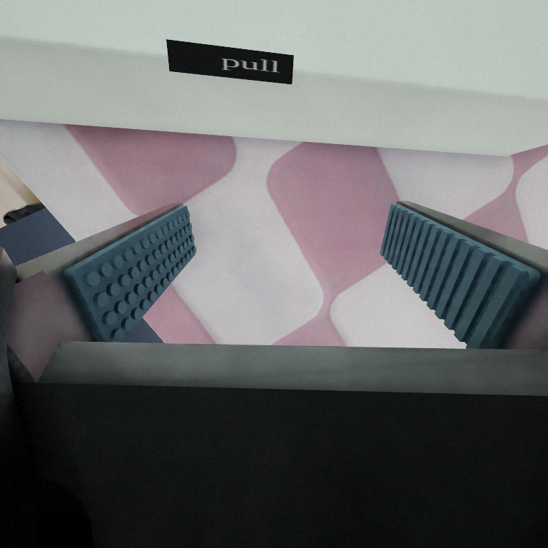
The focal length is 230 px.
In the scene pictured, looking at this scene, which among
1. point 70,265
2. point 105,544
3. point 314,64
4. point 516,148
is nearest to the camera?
point 105,544

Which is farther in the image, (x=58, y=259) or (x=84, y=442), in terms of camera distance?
(x=58, y=259)

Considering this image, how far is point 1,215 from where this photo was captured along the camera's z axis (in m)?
0.766

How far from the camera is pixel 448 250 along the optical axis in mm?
60

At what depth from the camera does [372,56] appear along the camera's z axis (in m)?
0.068

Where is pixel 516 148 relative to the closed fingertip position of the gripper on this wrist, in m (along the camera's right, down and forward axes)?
(0.126, -0.044, 0.015)

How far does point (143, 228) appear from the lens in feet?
0.223

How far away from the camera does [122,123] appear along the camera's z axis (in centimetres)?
10.6

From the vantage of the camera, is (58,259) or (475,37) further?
(475,37)

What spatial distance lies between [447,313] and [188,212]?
0.095 metres

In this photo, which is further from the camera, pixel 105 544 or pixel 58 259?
pixel 58 259

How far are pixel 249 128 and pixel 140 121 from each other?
0.048 m

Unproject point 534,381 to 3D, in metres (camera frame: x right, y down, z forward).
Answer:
(0.023, 0.010, 0.020)

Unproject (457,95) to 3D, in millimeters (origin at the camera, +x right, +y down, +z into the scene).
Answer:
(63, -61, 79)

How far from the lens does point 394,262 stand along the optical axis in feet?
0.292

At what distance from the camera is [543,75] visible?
0.076 m

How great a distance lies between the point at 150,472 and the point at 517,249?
7.0cm

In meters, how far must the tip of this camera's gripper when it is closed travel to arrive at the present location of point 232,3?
0.071

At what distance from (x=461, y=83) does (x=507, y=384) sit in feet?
0.315

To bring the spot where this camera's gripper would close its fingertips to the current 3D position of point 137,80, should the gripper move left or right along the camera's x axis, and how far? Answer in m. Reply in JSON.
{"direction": "left", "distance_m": 0.051}

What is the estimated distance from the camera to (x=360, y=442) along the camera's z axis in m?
0.016

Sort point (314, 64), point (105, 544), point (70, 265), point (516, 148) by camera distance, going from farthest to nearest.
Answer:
point (516, 148) → point (314, 64) → point (70, 265) → point (105, 544)

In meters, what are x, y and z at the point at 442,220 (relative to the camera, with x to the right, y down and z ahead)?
(0.049, -0.016, 0.067)

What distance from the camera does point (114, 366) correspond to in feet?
0.077

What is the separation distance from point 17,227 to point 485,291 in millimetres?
817

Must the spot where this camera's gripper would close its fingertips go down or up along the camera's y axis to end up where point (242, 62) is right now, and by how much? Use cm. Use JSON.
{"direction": "up", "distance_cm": 3.4}

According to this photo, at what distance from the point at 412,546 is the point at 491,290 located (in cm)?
5.5
